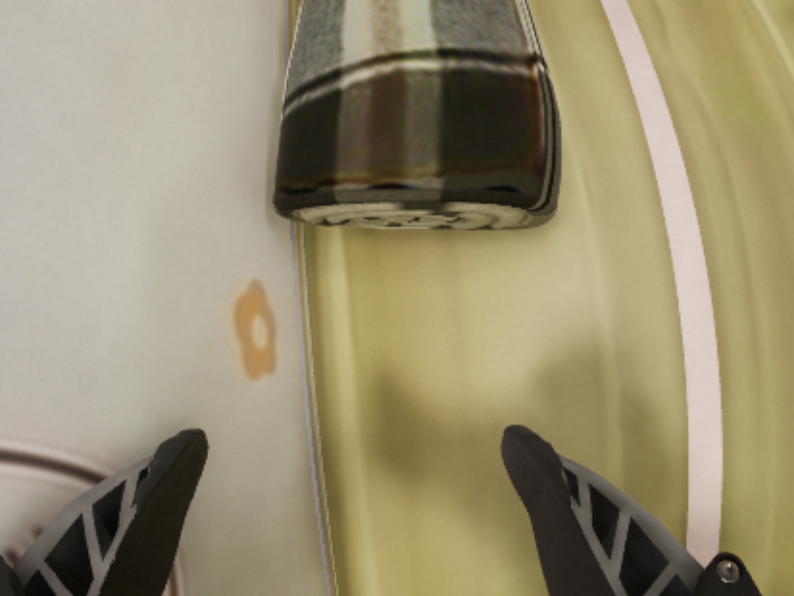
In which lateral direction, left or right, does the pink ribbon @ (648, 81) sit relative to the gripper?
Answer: right
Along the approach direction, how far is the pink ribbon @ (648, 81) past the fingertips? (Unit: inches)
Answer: 5.3 inches
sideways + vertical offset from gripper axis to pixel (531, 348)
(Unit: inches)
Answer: right 3.2 inches; down 1.1 inches
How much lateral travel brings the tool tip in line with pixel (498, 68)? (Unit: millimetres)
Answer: right 56 millimetres
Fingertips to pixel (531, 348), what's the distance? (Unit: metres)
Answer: 0.127 metres
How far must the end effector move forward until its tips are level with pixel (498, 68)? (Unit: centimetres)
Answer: 10.4 centimetres
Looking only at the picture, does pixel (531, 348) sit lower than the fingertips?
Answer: no
